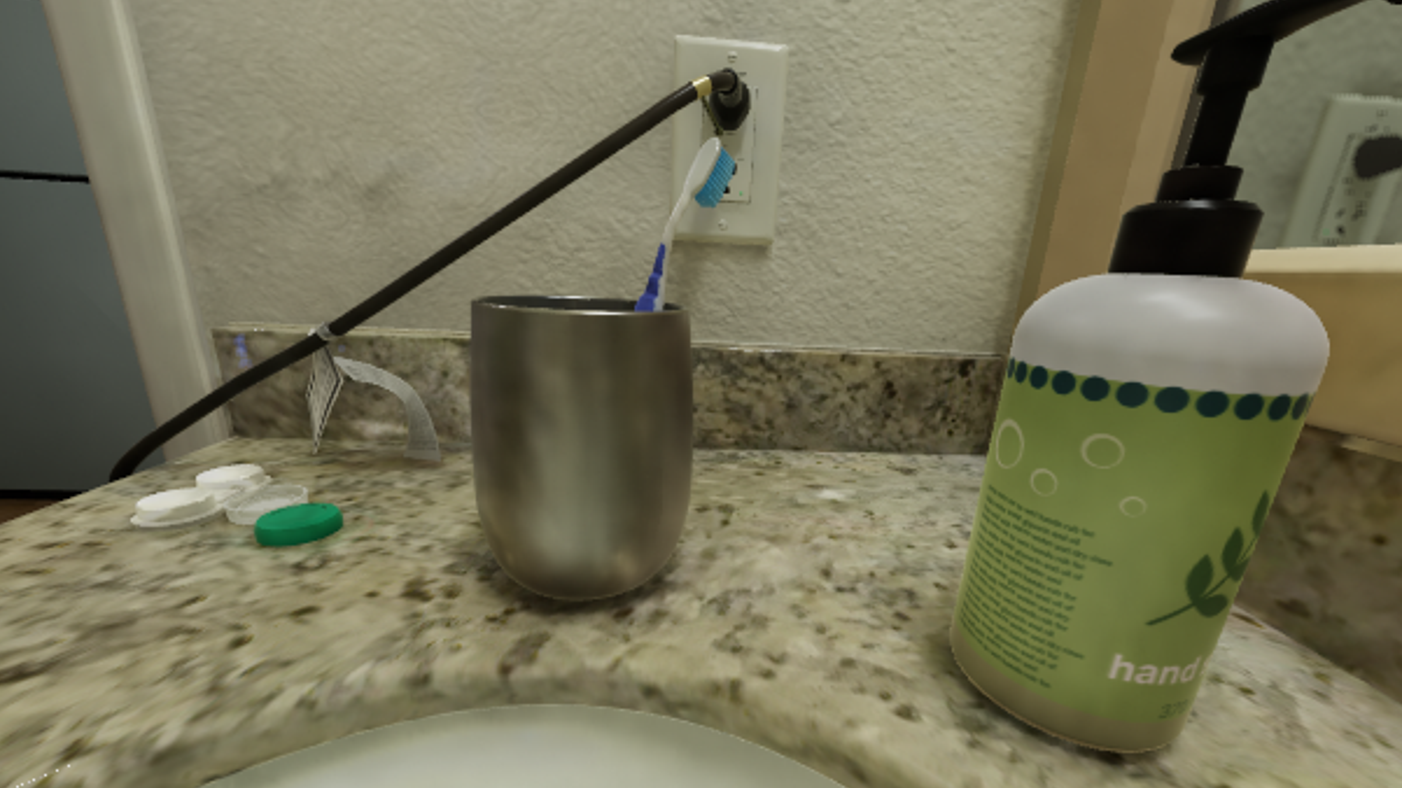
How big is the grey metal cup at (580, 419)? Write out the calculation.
Actual span ≈ 12.9 cm
Edge pixels: (580, 296), (580, 598)
Span in pixels = 598 - 296 = 302 px
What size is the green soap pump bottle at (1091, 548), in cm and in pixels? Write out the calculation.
Actual span ≈ 12.5 cm
Edge pixels: (1024, 721), (1199, 275)
Span in pixels = √((1199 - 1024)² + (721 - 275)²) = 479 px
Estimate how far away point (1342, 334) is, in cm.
19.1
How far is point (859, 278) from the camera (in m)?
0.384
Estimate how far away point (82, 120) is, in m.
0.316
